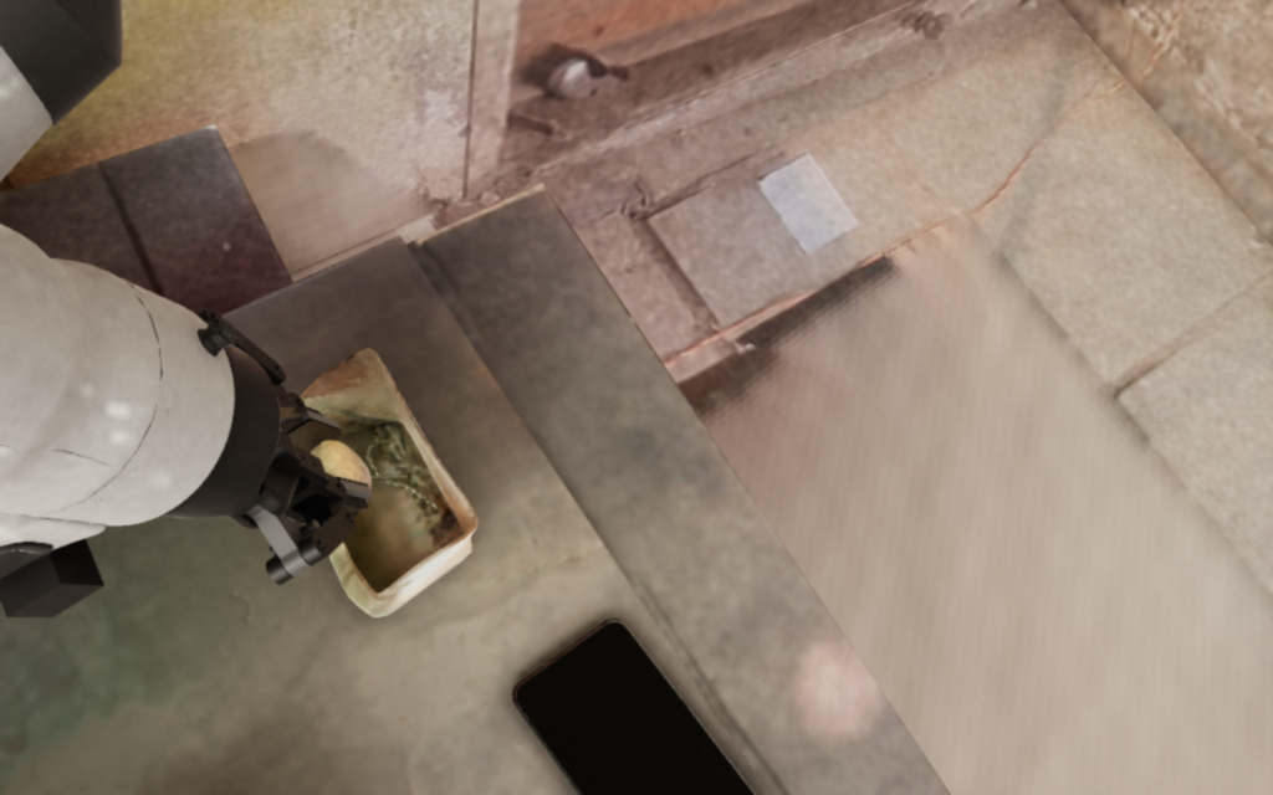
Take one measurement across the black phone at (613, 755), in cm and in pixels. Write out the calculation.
True span ~ 8.0 cm
Opposite edges: (572, 787), (684, 701)
Apparent span = sqrt((684 - 572)**2 + (787 - 701)**2) = 141 px
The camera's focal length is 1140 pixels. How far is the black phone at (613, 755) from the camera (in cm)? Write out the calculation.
Depth = focal length * true span / apparent span = 1140 * 8.0 / 141 = 64.7 cm
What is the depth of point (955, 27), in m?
2.10
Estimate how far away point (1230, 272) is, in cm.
198.0
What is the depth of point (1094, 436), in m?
1.80
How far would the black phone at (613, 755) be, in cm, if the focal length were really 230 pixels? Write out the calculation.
Depth = focal length * true span / apparent span = 230 * 8.0 / 141 = 13.0 cm
